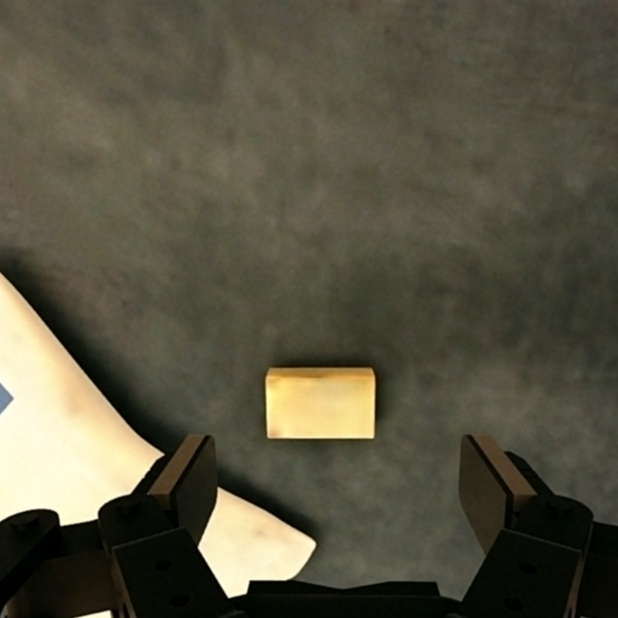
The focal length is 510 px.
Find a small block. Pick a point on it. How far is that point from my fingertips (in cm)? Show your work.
Where the fingertips would meet: pixel (336, 464), depth ≈ 15.1 cm
Small block: pixel (319, 399), depth ≈ 19.3 cm
Ahead = object depth - fingertip depth = 19.3 - 15.1 = 4.2 cm
Right of the fingertips ≈ -0.4 cm
Down from the fingertips ≈ -1.5 cm
Straight-line distance = √(ahead² + right² + down²) = √(4.2² + (-0.4)² + (-1.5)²) = 4.5 cm
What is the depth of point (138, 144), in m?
0.190
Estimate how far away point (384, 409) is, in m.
0.210
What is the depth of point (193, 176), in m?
0.192
